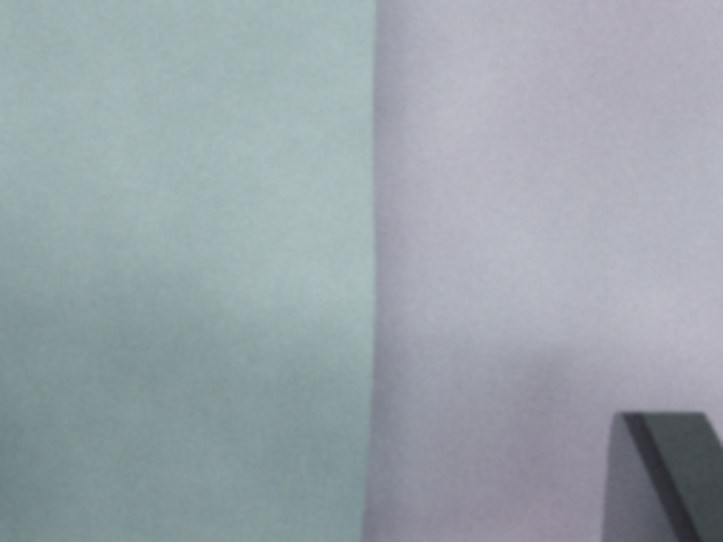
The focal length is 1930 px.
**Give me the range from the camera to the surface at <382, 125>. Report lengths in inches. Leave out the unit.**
7

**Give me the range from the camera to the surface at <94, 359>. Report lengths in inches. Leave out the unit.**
7

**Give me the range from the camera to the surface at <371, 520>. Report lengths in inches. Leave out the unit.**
7

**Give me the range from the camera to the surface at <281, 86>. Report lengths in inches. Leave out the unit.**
6

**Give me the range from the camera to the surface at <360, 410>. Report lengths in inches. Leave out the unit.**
7

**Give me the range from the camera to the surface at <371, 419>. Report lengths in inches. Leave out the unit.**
7

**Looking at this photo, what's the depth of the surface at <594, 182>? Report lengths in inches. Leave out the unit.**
7

